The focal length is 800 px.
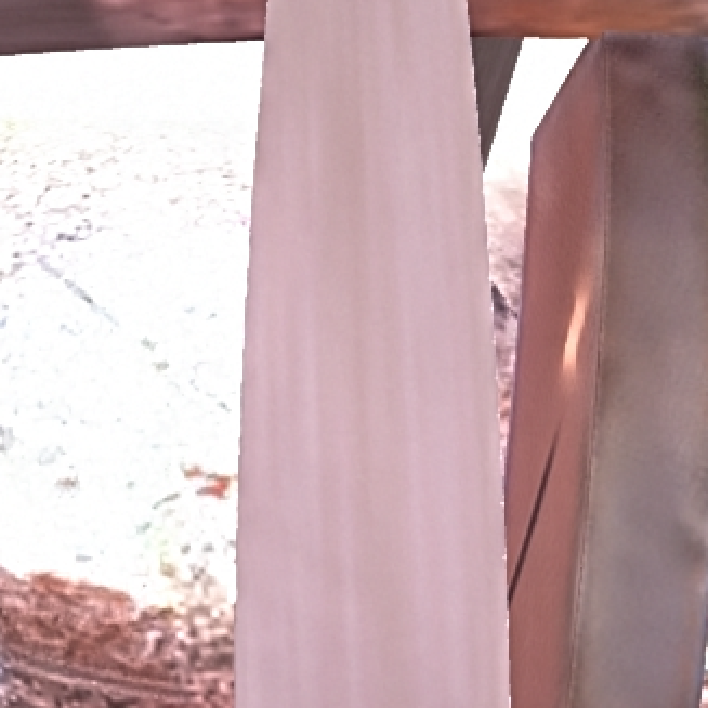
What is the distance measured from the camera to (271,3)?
0.418 ft

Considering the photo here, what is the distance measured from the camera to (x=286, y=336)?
0.112 meters

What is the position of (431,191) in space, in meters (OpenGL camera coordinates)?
(0.012, 0.024, -0.118)

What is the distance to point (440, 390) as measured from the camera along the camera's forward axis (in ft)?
0.362

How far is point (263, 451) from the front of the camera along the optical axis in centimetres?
10.8

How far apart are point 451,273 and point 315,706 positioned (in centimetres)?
6.4

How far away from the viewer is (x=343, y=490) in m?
0.107

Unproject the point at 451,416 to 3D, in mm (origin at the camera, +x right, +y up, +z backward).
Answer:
(13, -9, -109)

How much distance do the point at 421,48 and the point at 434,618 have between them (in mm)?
89

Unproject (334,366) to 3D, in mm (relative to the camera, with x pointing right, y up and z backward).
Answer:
(-3, -2, -111)

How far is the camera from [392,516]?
0.347ft

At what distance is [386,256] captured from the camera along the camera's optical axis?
115 mm

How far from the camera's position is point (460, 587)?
103mm

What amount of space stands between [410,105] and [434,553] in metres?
0.069

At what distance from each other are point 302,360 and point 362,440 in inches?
0.55

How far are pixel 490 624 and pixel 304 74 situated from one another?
8.8cm

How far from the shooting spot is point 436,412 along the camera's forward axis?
10.9cm
